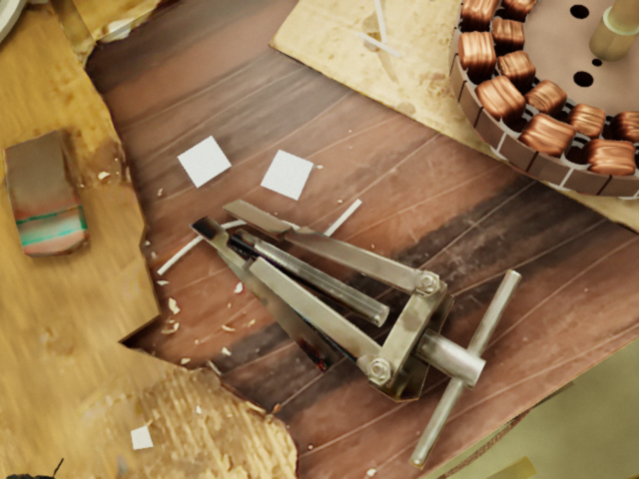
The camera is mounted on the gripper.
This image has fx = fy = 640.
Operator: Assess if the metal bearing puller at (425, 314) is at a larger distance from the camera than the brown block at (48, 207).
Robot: no
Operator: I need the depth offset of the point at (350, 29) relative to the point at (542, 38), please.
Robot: ~46 mm
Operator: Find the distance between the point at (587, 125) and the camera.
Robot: ~255 mm
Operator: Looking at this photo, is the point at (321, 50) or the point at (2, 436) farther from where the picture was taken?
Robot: the point at (321, 50)
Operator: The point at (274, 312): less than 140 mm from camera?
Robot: no
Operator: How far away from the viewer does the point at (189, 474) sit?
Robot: ~270 mm
